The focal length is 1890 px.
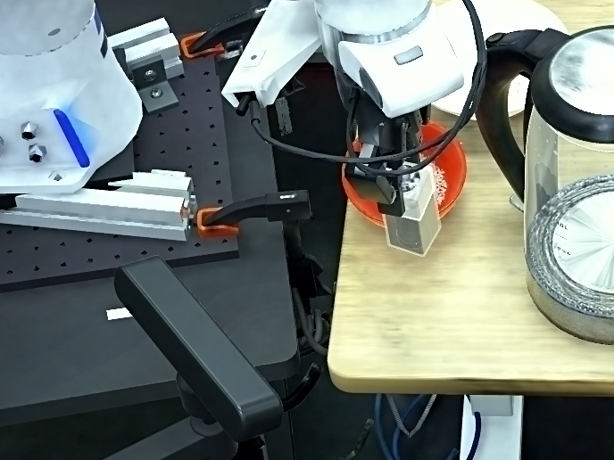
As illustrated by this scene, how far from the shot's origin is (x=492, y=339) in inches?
62.82

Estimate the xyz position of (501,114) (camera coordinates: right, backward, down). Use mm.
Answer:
(163, -1588, -97)

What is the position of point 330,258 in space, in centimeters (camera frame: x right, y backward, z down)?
(3.4, -269.4, 4.0)

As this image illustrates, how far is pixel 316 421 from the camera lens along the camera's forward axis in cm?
251.8

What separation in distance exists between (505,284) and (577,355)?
9.7 cm

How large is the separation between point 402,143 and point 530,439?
104.6 cm

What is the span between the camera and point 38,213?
1790 millimetres

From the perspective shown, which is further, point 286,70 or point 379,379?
point 379,379

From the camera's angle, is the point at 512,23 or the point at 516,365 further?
the point at 512,23

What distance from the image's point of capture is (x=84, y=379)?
169.3cm

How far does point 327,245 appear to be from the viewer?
8.888ft

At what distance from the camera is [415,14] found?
1.37m

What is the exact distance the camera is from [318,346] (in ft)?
5.94

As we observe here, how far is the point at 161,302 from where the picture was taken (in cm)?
130.7

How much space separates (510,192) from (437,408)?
2.799 feet

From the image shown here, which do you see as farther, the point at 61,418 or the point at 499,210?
the point at 61,418

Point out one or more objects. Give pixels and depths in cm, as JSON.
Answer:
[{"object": "clear glass kettle", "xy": [601, 250], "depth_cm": 148.8}]

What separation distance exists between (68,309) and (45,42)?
0.823 feet
